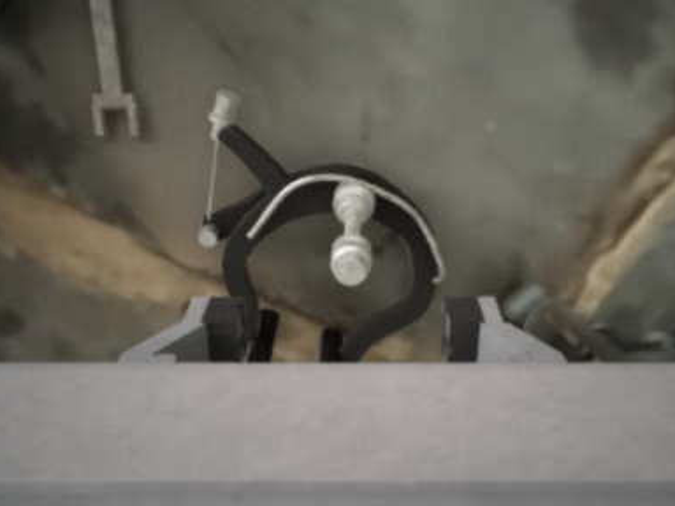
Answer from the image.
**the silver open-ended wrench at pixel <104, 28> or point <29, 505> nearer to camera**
point <29, 505>

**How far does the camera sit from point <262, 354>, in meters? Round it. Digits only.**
0.32

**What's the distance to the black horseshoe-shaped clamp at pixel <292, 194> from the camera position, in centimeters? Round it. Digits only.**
30

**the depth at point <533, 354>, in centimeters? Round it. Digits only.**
17

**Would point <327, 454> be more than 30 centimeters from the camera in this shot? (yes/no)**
No

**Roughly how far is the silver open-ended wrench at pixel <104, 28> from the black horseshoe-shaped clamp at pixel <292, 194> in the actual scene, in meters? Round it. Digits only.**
0.10

